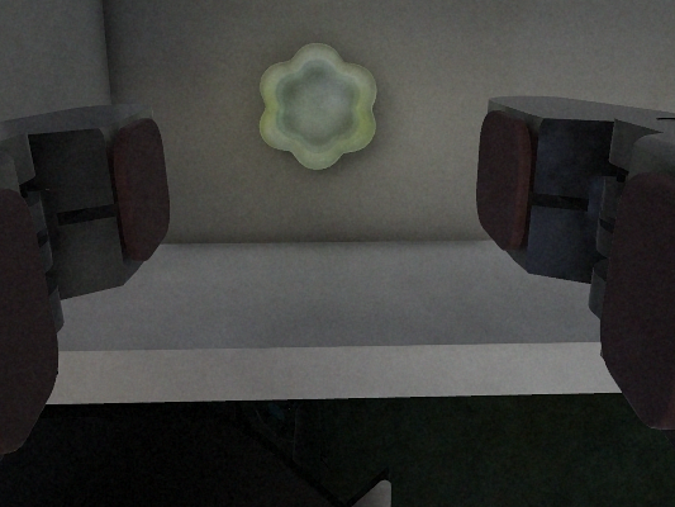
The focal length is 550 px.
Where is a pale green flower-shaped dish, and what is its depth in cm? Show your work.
Position in the image: (303, 115)
Edge pixels: (317, 43), (317, 169)
Size in pixels = 169 - 43 = 126 px
Real size ~ 5.1 cm
Distance = focal length * real size / size in pixels = 550 * 5.1 / 126 = 22.3 cm
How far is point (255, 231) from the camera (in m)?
0.27
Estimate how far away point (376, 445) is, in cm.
61.4
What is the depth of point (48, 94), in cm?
19.6
